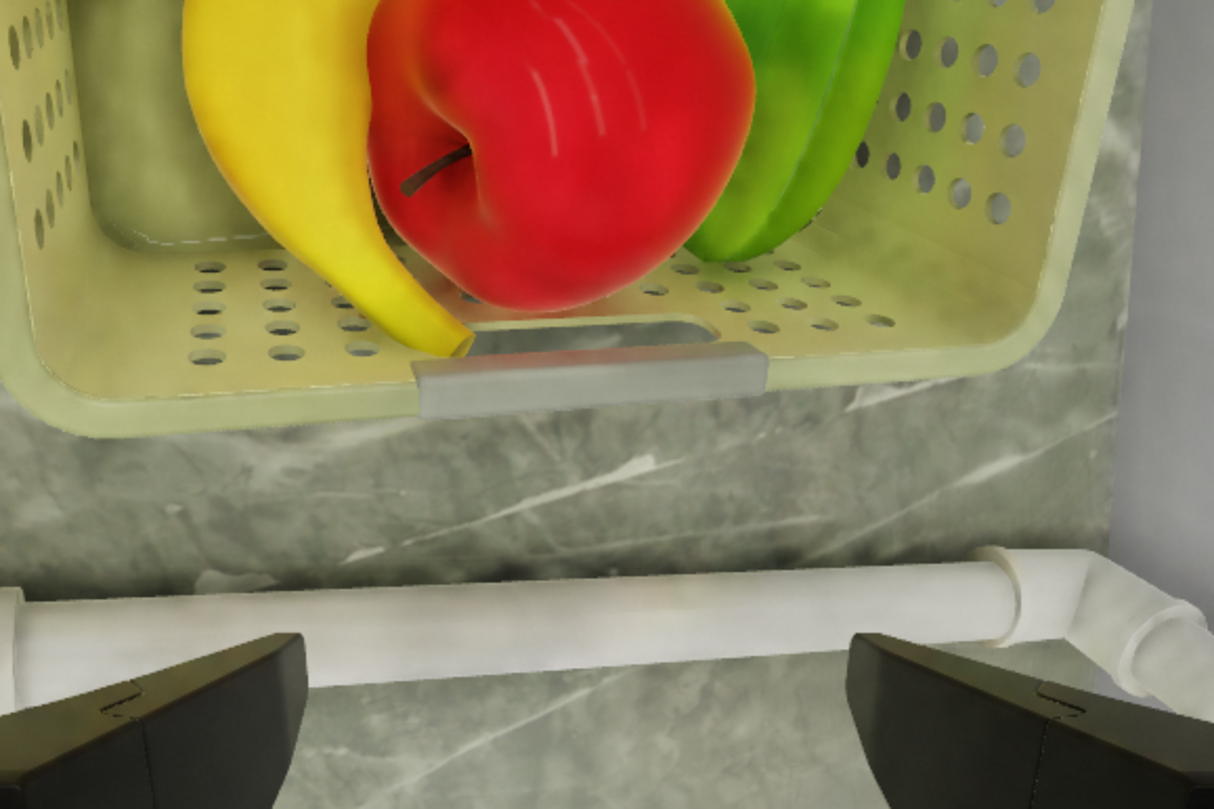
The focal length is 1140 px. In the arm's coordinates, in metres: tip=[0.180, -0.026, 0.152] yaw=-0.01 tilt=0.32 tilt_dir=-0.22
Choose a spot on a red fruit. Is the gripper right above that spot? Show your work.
Red fruit: pixel (516, 72)
Where the gripper would land: (391, 351)
Gap right in the image: about 0.012 m
Gap up in the image: about 0.073 m
Image right, in the arm's axes = (cos(yaw), sin(yaw)) = (cos(-0.01), sin(-0.01)) = (1.000, -0.010)
Image up, in the arm's axes = (-sin(yaw), cos(yaw)) = (0.010, 1.000)
Move = gap right * image right + gap up * image up = 0.012 * (1.000, -0.010) + 0.073 * (0.010, 1.000) = (0.013, 0.073) m
New position = tip + move = (0.180, -0.026) + (0.013, 0.073) = (0.193, 0.047) m
Length of the move = sqrt(0.013^2 + 0.073^2) = 0.074 m
Lined up (within 0.02 m)? 0.074 >= 0.02, so no
